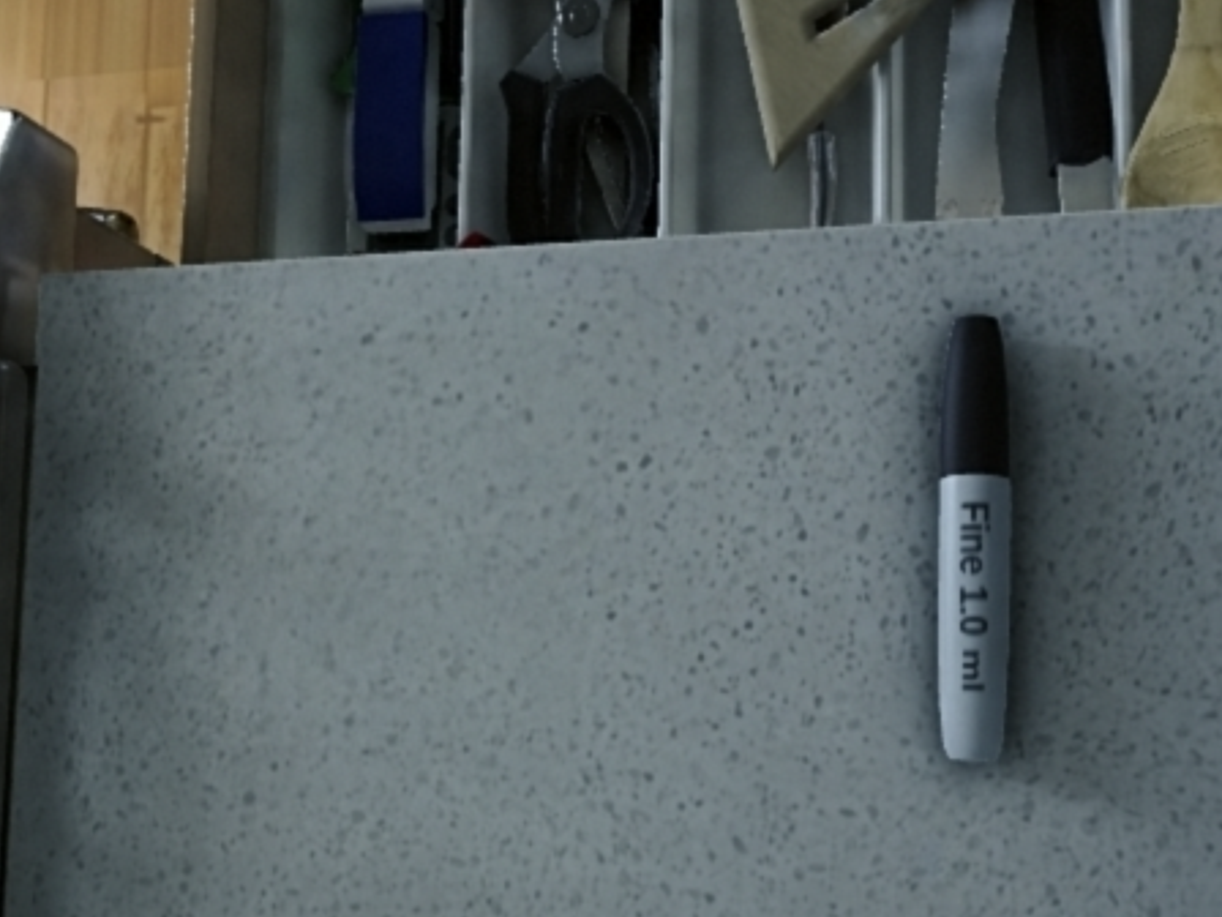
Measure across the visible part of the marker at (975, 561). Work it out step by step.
Physical size ≈ 13.8 cm
Edge pixels: (975, 313), (975, 760)
Size in pixels = 760 − 313 = 447 px
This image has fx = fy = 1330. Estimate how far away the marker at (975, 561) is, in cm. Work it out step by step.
Distance = focal length × physical size ÷ size in pixels = 1330 × 13.8 ÷ 447 = 41.1 cm
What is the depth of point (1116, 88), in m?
0.542
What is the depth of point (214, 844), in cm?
46.8
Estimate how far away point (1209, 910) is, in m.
0.401
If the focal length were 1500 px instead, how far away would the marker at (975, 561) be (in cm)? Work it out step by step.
Distance = focal length × physical size ÷ size in pixels = 1500 × 13.8 ÷ 447 = 46.3 cm
